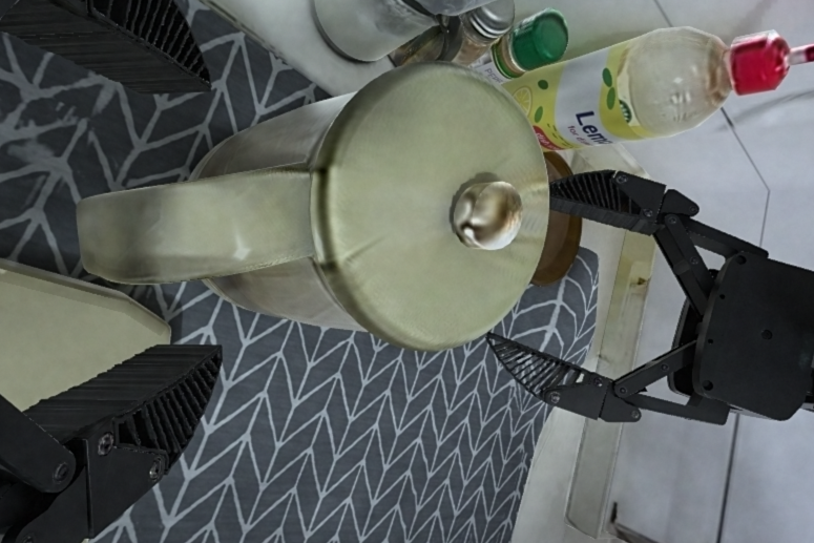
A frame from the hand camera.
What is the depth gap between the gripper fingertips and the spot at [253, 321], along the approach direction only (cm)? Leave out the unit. 13.9
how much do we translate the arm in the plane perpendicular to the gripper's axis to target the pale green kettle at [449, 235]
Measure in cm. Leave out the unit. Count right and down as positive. +9.6, +0.7
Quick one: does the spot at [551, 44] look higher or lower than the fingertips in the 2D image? higher
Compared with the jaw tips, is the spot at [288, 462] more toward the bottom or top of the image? bottom
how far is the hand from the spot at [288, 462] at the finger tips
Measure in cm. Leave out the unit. 23.7
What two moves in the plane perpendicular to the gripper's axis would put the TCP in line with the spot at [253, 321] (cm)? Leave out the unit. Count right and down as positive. -3.5, +7.1
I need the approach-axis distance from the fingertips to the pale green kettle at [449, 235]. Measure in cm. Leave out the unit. 2.7
